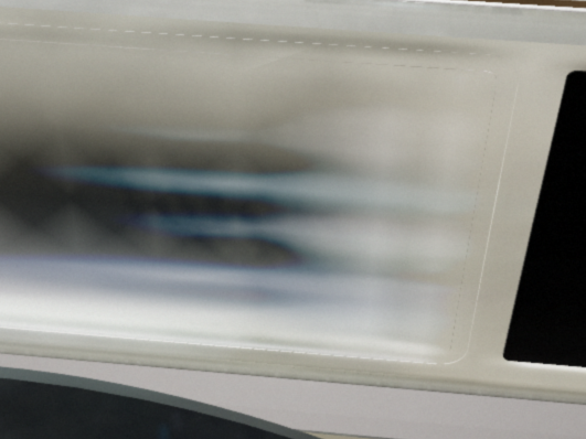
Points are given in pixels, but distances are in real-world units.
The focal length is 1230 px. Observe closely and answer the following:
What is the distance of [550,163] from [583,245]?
0.040 m

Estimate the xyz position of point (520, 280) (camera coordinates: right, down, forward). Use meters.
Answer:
(0.081, 0.022, 0.441)

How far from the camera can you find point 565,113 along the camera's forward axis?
0.387m

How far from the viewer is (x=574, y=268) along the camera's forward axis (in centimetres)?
43.5

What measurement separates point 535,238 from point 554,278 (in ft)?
0.070

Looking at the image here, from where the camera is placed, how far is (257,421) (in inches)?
18.58

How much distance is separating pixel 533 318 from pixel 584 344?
0.079 ft

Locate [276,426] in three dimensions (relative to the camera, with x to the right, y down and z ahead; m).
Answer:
(-0.006, 0.080, 0.473)

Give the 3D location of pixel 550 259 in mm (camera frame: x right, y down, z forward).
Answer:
(90, 14, 433)

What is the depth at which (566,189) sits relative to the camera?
1.342ft

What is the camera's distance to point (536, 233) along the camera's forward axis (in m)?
0.424

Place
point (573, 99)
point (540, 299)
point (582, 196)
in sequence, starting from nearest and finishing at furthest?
point (573, 99)
point (582, 196)
point (540, 299)

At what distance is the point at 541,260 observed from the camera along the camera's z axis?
43.3 centimetres

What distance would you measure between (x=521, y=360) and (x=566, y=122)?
4.62 inches

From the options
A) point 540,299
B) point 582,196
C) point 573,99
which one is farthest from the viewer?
point 540,299

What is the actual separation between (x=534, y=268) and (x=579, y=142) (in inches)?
2.33

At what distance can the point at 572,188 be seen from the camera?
409mm

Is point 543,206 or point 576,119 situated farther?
point 543,206

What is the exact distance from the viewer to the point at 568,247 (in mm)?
428

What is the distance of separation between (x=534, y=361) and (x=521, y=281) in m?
0.045

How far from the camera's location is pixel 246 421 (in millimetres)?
473

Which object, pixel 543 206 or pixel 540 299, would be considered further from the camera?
pixel 540 299
